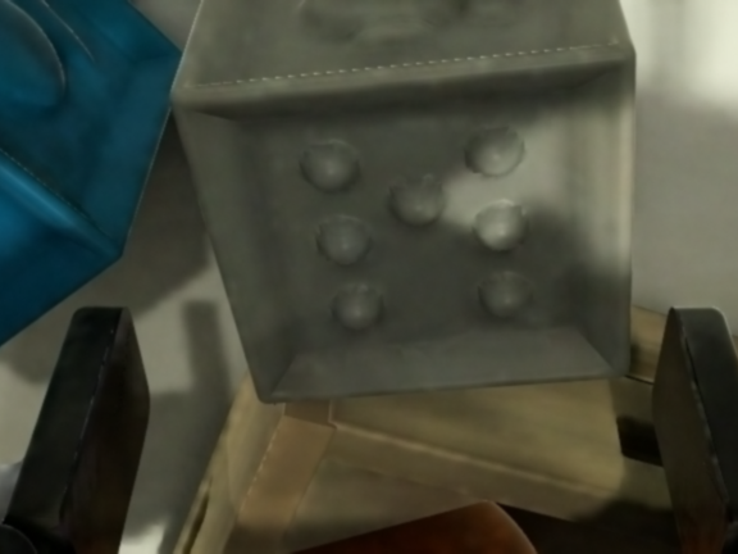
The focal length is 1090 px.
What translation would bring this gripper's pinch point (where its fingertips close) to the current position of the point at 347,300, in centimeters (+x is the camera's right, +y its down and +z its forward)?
(-0.7, -0.1, -0.9)

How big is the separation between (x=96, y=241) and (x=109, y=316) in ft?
0.033

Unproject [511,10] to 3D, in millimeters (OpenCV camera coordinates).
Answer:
(19, -35, 142)

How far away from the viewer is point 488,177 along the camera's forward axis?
14.0cm

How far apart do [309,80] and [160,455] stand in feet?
0.488

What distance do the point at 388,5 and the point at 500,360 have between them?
0.053 meters

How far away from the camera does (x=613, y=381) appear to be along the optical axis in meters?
0.197

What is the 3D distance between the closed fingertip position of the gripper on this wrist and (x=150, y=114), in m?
0.049

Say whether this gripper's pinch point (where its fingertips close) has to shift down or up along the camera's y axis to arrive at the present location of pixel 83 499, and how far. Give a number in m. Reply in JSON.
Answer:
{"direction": "down", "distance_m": 0.021}

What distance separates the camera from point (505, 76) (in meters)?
0.126

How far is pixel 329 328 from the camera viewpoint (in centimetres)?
15.8

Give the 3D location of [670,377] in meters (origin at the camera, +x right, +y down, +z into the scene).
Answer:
(0.041, 0.014, 0.147)

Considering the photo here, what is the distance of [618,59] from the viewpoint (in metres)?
0.124

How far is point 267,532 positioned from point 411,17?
0.091 m

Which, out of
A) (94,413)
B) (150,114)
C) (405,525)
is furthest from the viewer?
(405,525)

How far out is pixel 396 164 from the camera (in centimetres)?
13.9

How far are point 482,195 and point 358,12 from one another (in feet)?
0.095

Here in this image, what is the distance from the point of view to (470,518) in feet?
0.703

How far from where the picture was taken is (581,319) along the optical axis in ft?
0.508

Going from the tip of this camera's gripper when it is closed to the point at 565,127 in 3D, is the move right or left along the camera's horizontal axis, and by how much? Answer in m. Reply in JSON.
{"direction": "right", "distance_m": 0.020}

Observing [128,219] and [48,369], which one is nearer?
[128,219]

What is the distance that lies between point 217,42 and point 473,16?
0.033m

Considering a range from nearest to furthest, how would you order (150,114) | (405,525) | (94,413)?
(94,413), (150,114), (405,525)

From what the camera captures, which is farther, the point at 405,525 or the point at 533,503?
the point at 405,525

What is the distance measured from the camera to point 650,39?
18.1cm

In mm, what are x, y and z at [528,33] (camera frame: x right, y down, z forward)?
(20, -31, 138)
